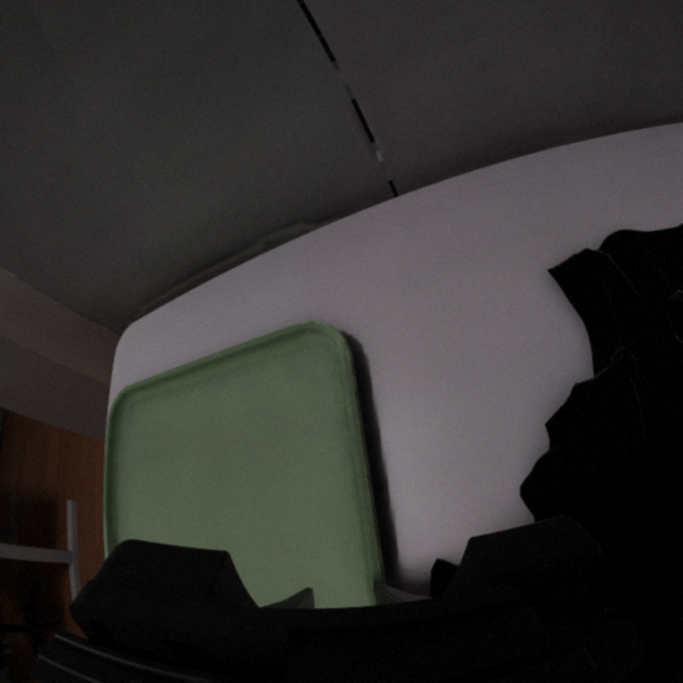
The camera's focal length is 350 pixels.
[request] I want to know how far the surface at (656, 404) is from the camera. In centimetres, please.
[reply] 12 centimetres.
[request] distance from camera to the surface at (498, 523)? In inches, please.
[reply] 6 inches.
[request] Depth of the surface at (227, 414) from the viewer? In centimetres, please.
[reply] 25 centimetres.
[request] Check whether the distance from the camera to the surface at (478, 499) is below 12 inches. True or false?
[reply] True.
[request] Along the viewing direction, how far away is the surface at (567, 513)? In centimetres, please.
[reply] 14 centimetres.
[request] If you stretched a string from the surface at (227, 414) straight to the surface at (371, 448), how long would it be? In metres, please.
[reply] 0.11 metres.
